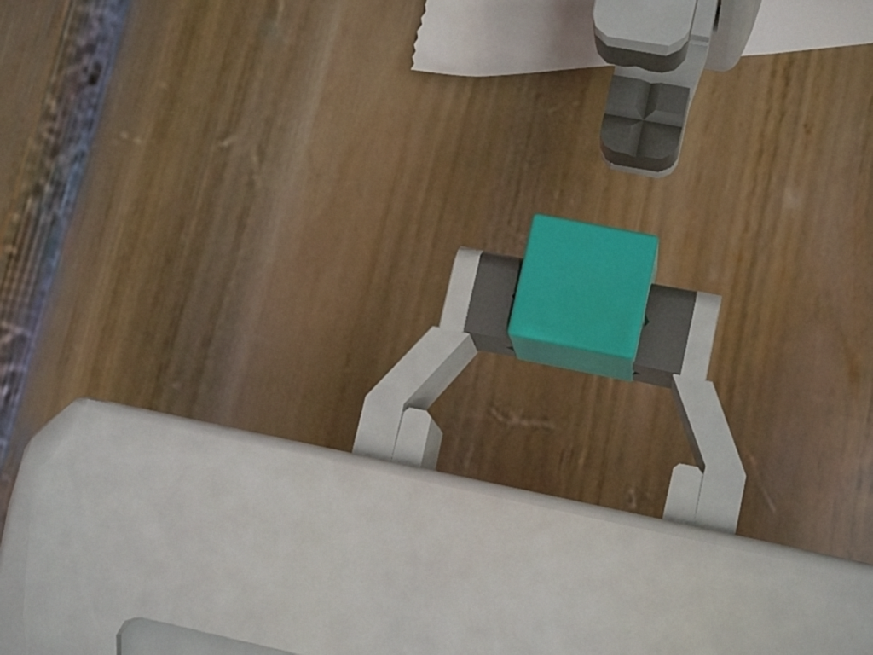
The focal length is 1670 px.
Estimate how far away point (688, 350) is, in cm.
32.3
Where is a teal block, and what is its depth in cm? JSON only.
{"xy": [593, 271], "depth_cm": 32.3}
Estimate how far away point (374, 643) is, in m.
0.309
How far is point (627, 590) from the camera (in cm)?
30.5
